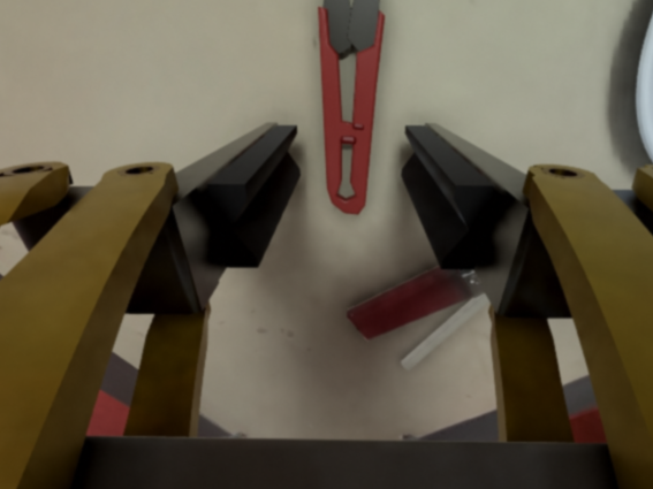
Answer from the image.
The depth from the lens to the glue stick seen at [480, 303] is 16.9 centimetres.
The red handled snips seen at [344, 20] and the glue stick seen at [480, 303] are 15.0 centimetres apart.
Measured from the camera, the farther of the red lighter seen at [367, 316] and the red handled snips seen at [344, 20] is the red lighter.
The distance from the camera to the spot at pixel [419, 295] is 16.3 centimetres.
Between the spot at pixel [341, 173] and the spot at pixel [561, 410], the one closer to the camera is the spot at pixel [561, 410].
